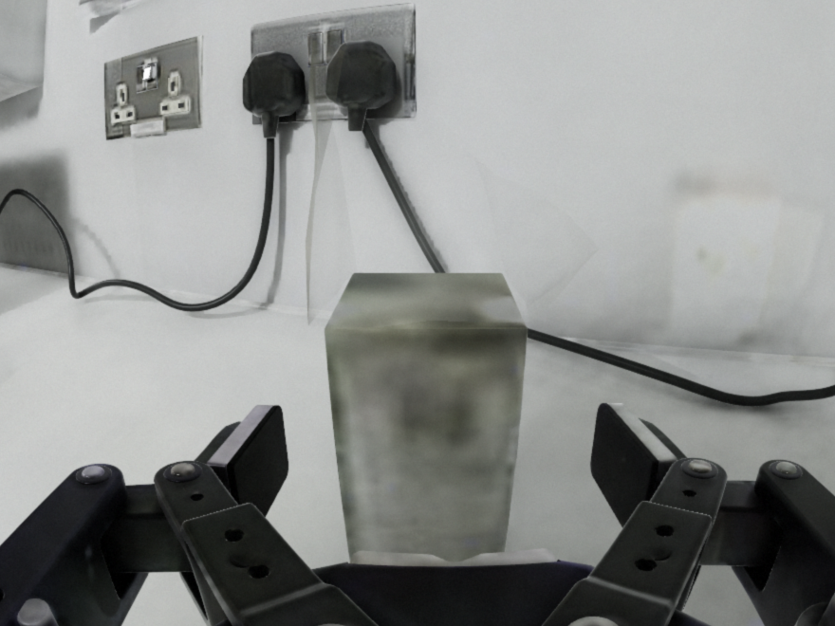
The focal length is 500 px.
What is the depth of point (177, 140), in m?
0.427
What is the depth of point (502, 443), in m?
0.103
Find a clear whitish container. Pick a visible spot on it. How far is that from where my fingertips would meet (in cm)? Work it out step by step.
Where the fingertips would meet: pixel (436, 423), depth ≈ 14.2 cm
Clear whitish container: pixel (442, 292), depth ≈ 9.5 cm
Forward = object depth − fingertip depth = 9.5 − 14.2 = -4.7 cm
Right of the fingertips ≈ 0.0 cm
Down from the fingertips ≈ -4.0 cm
Straight-line distance = √(forward² + right² + down²) = √((-4.7)² + 0.0² + (-4.0)²) = 6.2 cm
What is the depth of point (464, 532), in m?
0.110
